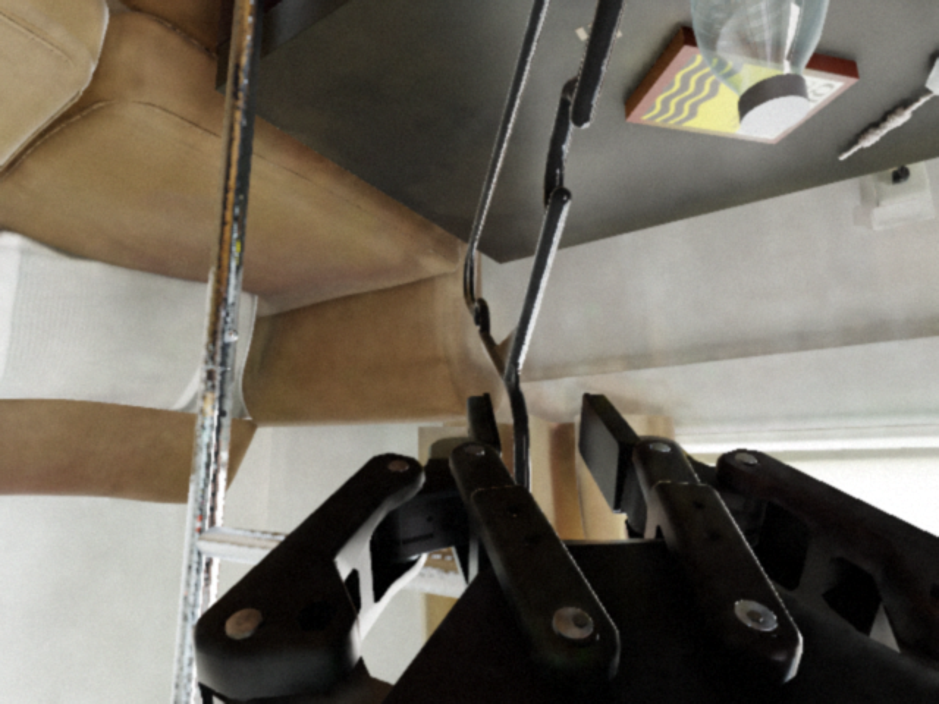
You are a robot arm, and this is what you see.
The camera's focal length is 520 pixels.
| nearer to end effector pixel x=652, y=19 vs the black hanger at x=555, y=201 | The black hanger. |
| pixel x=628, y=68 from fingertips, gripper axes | Right 0.149 m, up 0.177 m, forward 0.386 m. |
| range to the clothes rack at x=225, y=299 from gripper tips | 0.306 m. |
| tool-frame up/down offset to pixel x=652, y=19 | Up 0.204 m. |
